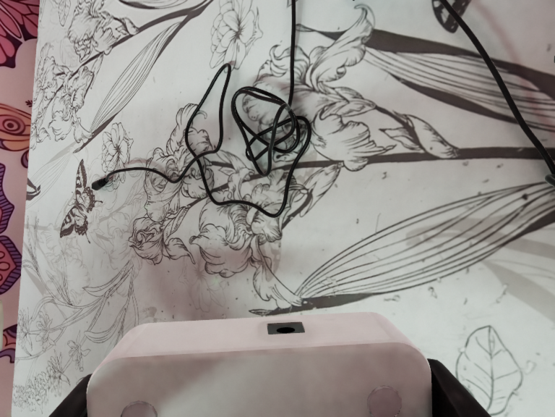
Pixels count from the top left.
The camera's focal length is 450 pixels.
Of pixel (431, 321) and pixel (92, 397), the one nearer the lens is pixel (92, 397).
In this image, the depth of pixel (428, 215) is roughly 23.6 cm.
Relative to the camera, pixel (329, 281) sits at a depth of 27.2 cm.
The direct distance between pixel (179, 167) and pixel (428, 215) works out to 21.2 cm.
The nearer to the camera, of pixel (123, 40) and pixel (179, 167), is pixel (179, 167).
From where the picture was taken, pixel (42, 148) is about 54.2 cm away.
